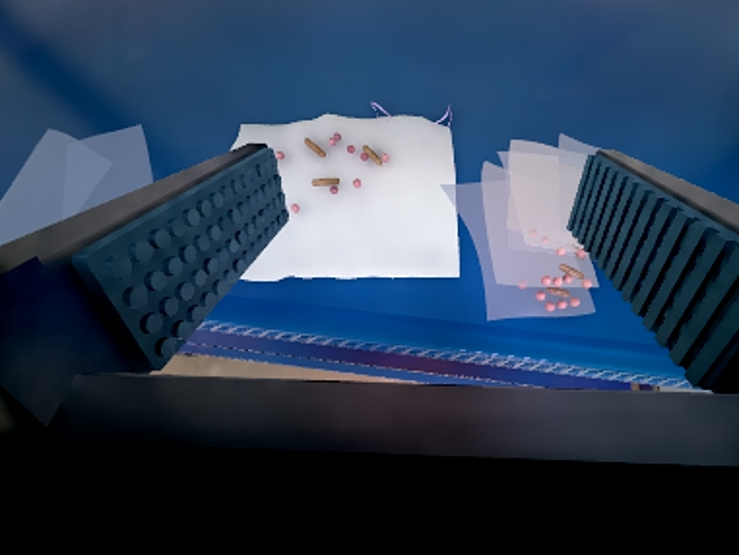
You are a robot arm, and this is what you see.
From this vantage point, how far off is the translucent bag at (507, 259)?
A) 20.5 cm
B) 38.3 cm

A

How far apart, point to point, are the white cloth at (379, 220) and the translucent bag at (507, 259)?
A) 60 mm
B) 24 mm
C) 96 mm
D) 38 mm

C

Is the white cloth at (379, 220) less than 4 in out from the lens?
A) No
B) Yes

A

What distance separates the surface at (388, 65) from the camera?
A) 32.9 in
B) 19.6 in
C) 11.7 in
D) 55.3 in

C

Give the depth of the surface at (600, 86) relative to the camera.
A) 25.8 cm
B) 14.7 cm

A

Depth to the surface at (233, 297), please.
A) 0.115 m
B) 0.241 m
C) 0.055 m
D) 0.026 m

B

